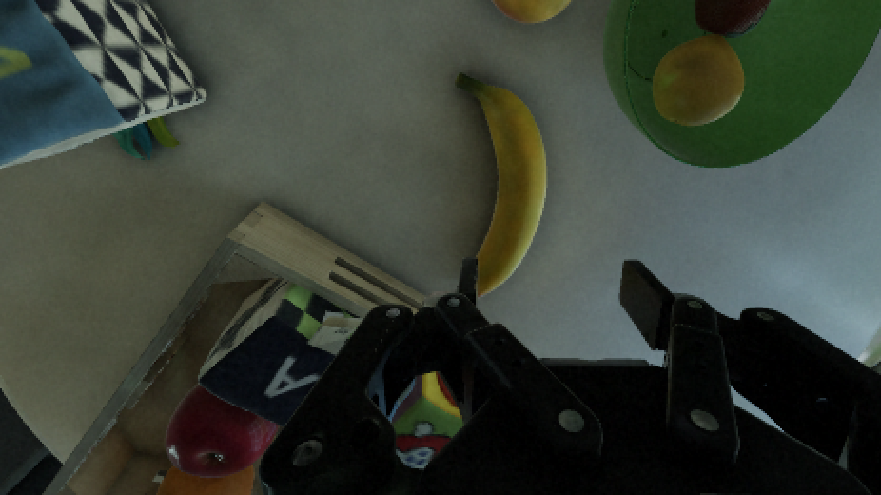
### Camera view: the block at pixel (73, 37) left or right of the gripper?
Left.

### How much lateral travel brings the tool tip in line with the yellow banana at pixel (512, 206), in inches?
Left by 0.4 inches.

### Compute the distance from the fingertips to the spot at pixel (44, 132). (in inches)
9.1 inches.

### In a straight line, how far is the small round fruit at pixel (689, 73) from the fingertips, in inches?
6.6 inches.

### Does pointing the jaws straight at the block at pixel (73, 37) require an upward or a downward shift in the gripper camera image?
Up.

### 0.87 inches forward along the gripper axis — would that still leave it short of the block at pixel (73, 37)?
No.

